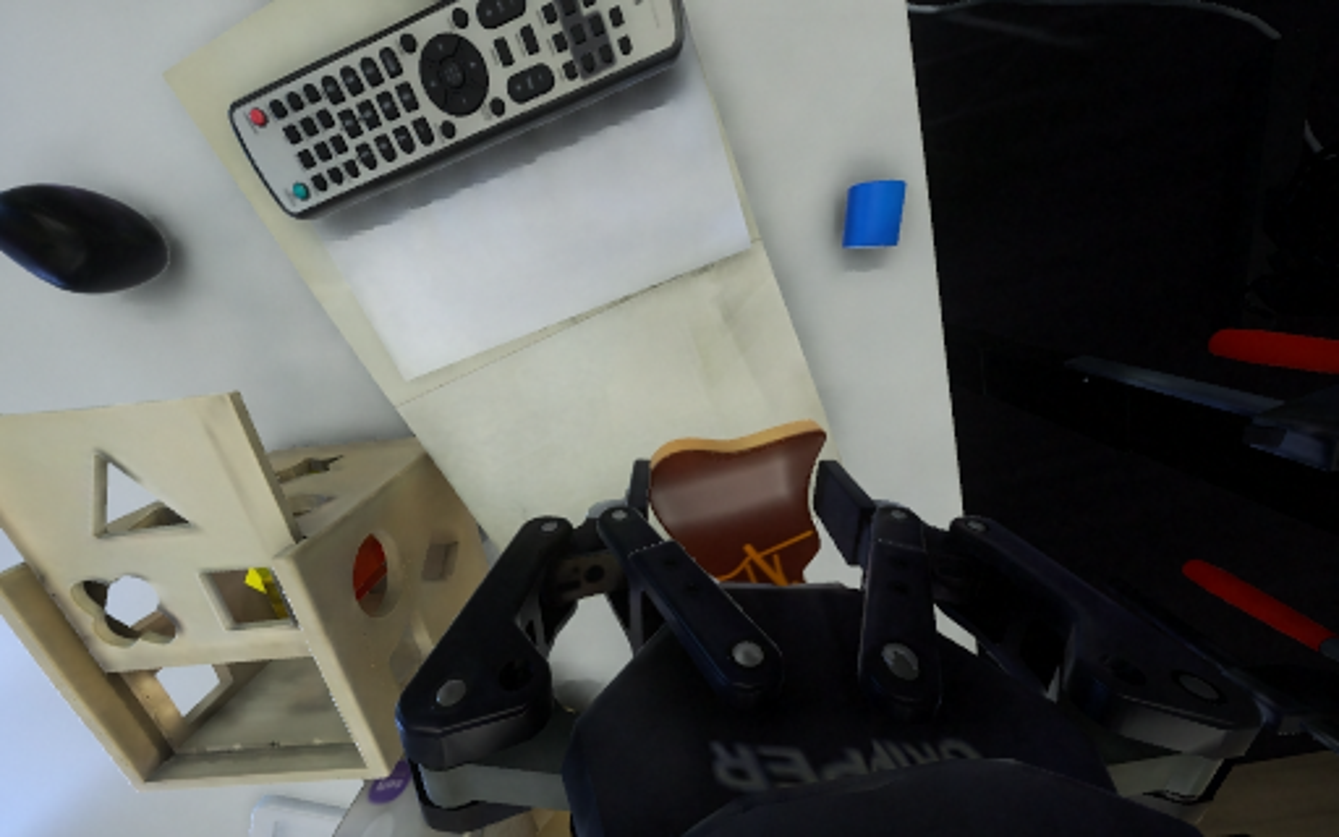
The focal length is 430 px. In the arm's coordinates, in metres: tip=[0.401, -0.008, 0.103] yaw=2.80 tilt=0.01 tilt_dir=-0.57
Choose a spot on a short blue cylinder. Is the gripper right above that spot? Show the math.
Short blue cylinder: pixel (874, 228)
Spot straight below the gripper: (708, 399)
Gap right in the image ≈ 0.091 m
Gap up in the image ≈ 0.097 m
Image right, in the arm's axes = (cos(yaw), sin(yaw)) = (cos(2.80), sin(2.80)) = (-0.942, 0.335)
Image up, in the arm's axes = (-sin(yaw), cos(yaw)) = (-0.335, -0.942)
Move = gap right · image right + gap up · image up = 0.091 · (-0.942, 0.335) + 0.097 · (-0.335, -0.942) = (-0.118, -0.061) m
New position = tip + move = (0.401, -0.008) + (-0.118, -0.061) = (0.283, -0.069) m
Length of the move = √((-0.118)² + (-0.061)²) = 0.133 m
Lined up (within 0.02 m)? 0.133 ≥ 0.02, so no
